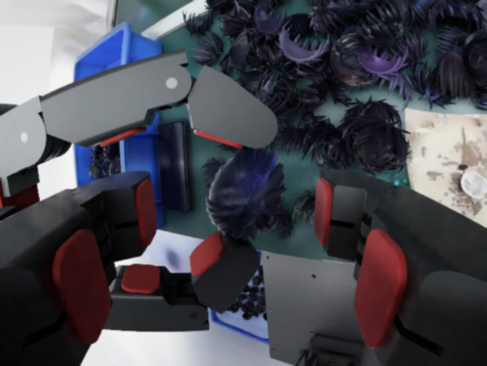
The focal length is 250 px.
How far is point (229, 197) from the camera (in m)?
0.144
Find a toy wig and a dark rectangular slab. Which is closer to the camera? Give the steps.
Toy wig: at (229, 213), depth ~ 14.6 cm
Dark rectangular slab: at (173, 143), depth ~ 42.3 cm
Comparison: 14.6 < 42.3
Answer: toy wig
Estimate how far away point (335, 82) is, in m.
0.246
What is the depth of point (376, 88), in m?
0.241
